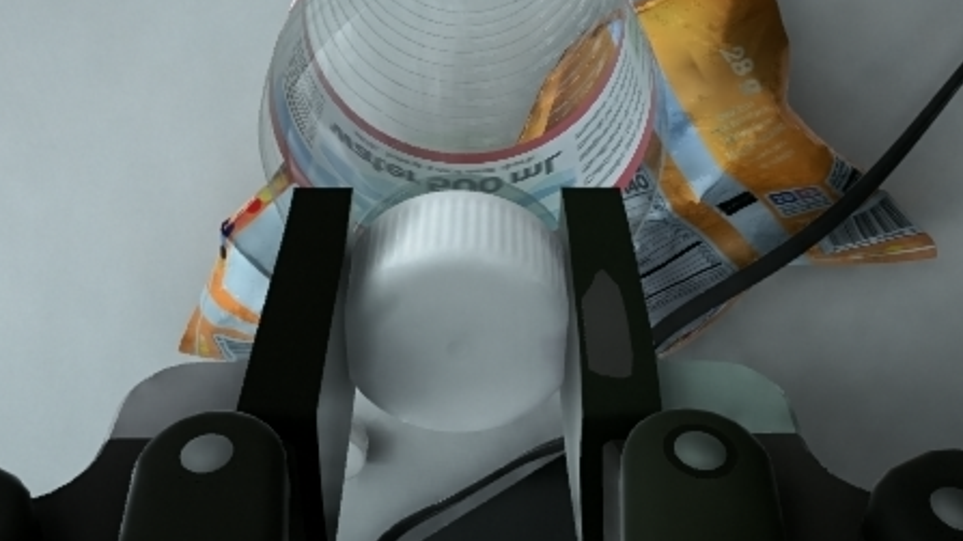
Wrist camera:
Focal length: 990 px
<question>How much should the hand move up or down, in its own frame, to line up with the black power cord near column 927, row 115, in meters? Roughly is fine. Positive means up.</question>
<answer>-0.07</answer>
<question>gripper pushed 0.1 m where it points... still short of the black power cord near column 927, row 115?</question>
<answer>yes</answer>
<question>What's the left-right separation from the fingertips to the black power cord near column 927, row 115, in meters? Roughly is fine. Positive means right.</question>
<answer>0.15</answer>
